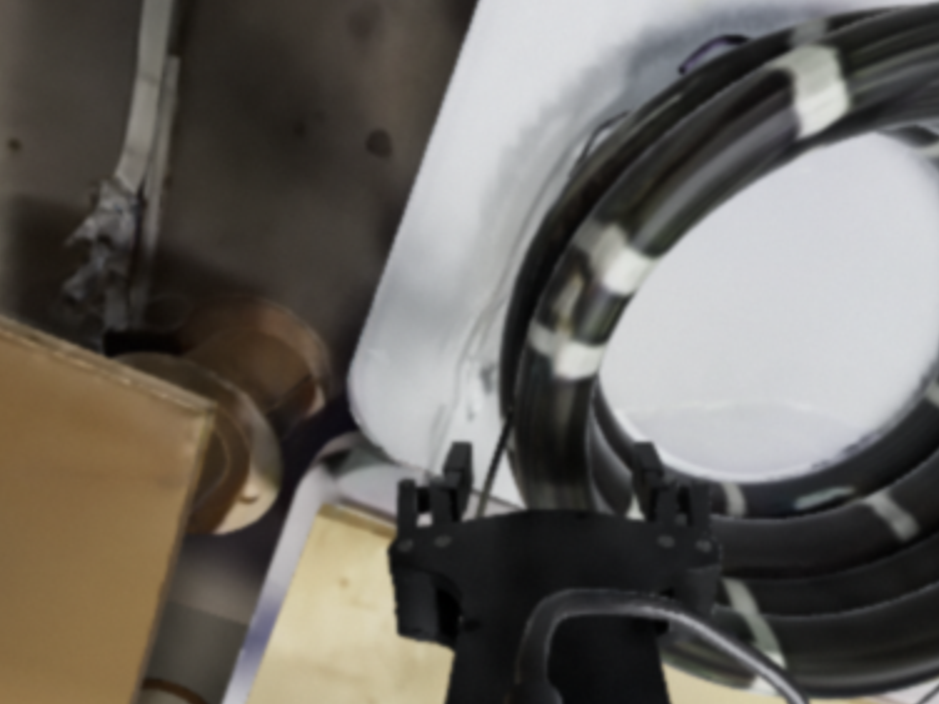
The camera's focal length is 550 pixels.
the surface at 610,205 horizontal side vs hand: Right
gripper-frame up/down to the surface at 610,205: 0.094m up
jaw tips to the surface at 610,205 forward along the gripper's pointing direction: 0.007m
